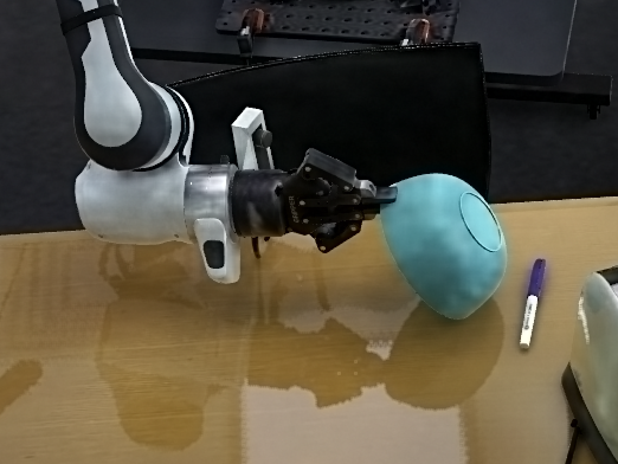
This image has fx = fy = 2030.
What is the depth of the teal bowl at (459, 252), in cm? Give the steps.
True size ≈ 16.0 cm
Edge pixels: (413, 176), (479, 307)
Size in the image = √((479 - 413)² + (307 - 176)²) = 147 px
Depth = focal length × true size / size in the image = 2030 × 16.0 / 147 = 221.0 cm
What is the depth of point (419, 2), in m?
2.608
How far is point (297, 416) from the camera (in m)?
2.158
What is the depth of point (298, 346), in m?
2.237
